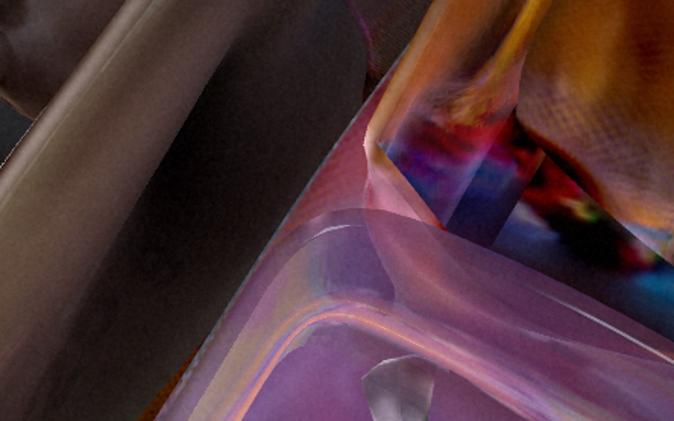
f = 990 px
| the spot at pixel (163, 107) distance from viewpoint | 256 mm |
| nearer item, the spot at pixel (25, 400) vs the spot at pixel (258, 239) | The spot at pixel (25, 400) |
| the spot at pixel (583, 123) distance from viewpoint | 188 mm |
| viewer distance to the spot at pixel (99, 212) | 257 mm |
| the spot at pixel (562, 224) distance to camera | 223 mm |
